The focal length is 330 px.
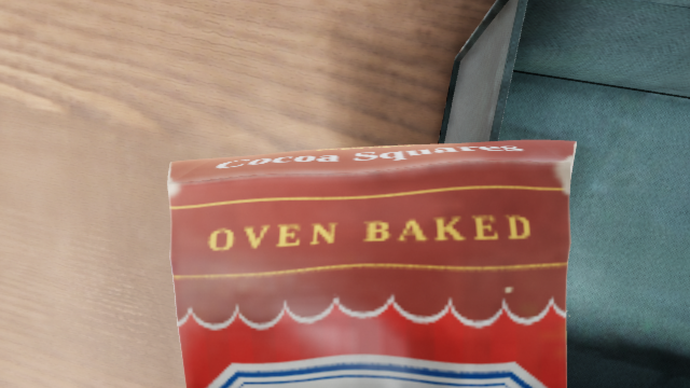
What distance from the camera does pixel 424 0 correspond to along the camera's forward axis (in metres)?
0.183

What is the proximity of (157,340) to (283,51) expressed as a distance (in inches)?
7.61

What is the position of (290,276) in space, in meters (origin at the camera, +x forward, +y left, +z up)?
(0.044, 0.007, -0.011)

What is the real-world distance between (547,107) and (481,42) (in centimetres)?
6.4

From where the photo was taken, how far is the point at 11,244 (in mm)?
211

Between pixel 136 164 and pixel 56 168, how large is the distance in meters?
0.052

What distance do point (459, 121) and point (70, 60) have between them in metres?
0.229

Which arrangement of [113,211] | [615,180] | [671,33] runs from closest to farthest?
1. [671,33]
2. [615,180]
3. [113,211]

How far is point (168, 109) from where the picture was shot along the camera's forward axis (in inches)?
7.78

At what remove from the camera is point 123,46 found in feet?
0.646

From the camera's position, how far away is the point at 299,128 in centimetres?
19.3

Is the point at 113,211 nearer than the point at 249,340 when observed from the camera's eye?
No

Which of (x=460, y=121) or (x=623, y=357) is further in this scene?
(x=623, y=357)

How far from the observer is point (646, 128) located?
177 millimetres

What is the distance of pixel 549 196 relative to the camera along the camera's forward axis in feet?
0.144

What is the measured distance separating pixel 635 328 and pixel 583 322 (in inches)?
1.09

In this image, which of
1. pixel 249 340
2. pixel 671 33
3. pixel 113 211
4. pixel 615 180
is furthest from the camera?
pixel 113 211

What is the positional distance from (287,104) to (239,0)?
0.065m

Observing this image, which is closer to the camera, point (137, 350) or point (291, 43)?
point (291, 43)

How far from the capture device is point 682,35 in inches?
4.79

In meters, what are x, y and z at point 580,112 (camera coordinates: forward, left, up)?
(0.179, -0.128, 0.044)

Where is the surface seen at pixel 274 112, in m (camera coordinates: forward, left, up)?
(0.193, 0.041, 0.048)

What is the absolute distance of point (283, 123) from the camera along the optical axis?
19.3 centimetres
